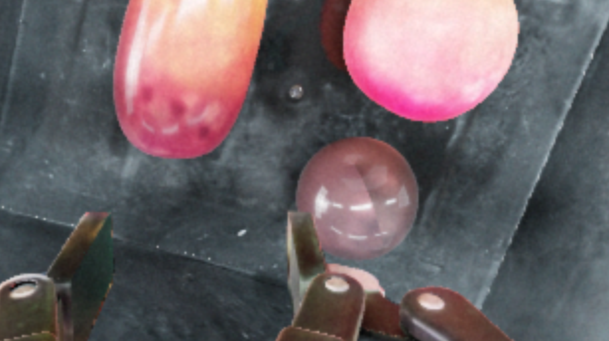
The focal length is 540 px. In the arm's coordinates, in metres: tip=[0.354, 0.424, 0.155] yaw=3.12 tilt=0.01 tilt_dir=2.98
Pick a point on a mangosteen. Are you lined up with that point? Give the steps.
Mangosteen: pixel (365, 199)
Spot straight below the gripper: (215, 138)
Offset right in the image ≈ 0.070 m
Offset up in the image ≈ -0.027 m
Image right, in the arm's axes = (cos(yaw), sin(yaw)) = (cos(3.12), sin(3.12)) = (-1.000, 0.022)
Image up, in the arm's axes = (-sin(yaw), cos(yaw)) = (-0.022, -1.000)
Move = offset right * image right + offset up * image up = 0.070 * (-1.000, 0.022) + (-0.027) * (-0.022, -1.000) = (-0.069, 0.029) m
New position = tip + move = (0.354, 0.424) + (-0.069, 0.029) = (0.285, 0.453) m
Length of the move = sqrt((-0.069)^2 + 0.029^2) = 0.075 m
Lined up (within 0.02 m)? 0.075 >= 0.02, so no
